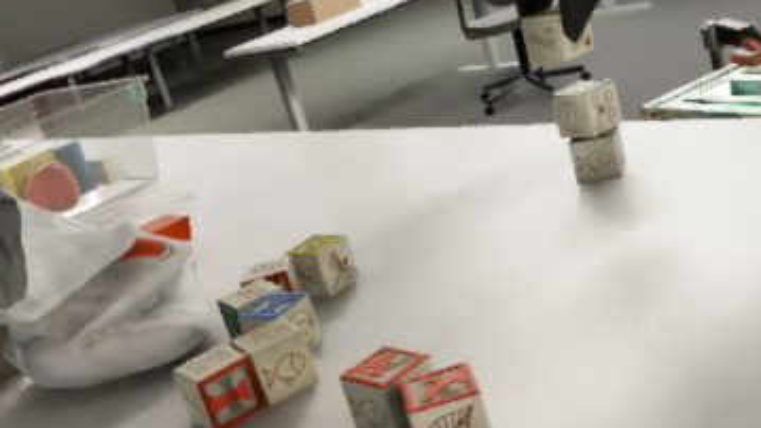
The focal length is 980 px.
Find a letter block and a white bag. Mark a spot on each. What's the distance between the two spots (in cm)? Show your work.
Letter block: pixel (545, 34), depth ≈ 60.6 cm
White bag: pixel (100, 306), depth ≈ 57.4 cm
Gap in the image plane ≈ 31.7 cm
Depth gap = 60.6 - 57.4 = 3.2 cm
Total distance = √(gap in the image plane² + depth gap²) = √(31.7² + 3.2²) = 31.9 cm
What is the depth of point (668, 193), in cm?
59.2
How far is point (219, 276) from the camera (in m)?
0.714
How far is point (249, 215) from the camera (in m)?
0.849
